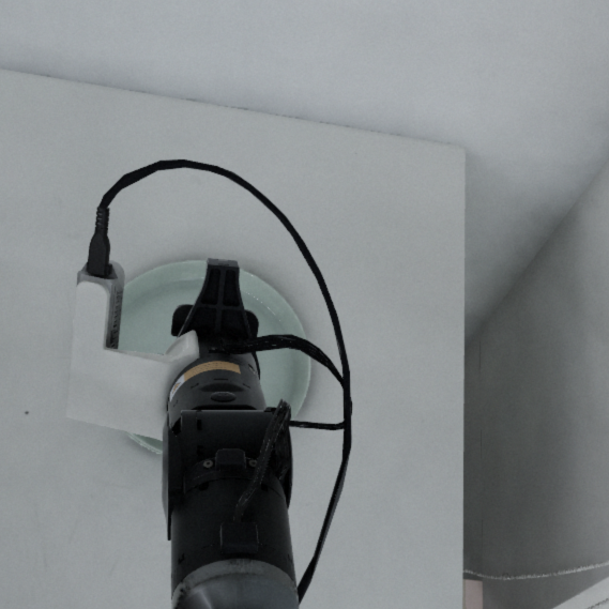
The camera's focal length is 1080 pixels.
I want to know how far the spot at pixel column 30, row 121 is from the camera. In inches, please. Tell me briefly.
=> It's 39.6 in away.
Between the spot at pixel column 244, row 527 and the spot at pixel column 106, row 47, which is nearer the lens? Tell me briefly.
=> The spot at pixel column 244, row 527, it seems.
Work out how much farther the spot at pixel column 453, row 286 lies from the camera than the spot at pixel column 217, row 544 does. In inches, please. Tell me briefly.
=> Approximately 20.9 in.
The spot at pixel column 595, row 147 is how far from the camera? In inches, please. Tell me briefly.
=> Looks like 42.2 in.
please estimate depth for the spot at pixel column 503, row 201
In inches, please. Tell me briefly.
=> Looks like 46.0 in.
